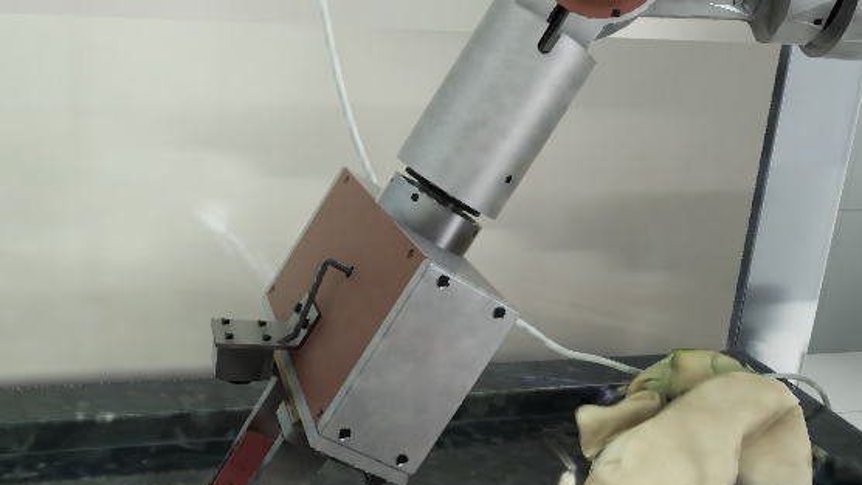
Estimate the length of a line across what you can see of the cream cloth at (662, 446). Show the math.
True span ≈ 13.1 cm
Endpoints: (584, 456), (807, 430)
Span in the image = sqrt((807 - 584)^2 + (456 - 430)^2) = 225 px
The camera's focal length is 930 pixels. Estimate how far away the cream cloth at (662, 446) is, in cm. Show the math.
Distance from the camera = focal length * true span / span in the image = 930 * 13.1 / 225 = 54.1 cm
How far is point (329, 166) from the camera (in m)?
0.70
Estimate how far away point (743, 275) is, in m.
0.86
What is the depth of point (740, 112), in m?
0.79
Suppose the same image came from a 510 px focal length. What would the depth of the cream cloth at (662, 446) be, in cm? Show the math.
Distance from the camera = focal length * true span / span in the image = 510 * 13.1 / 225 = 29.7 cm
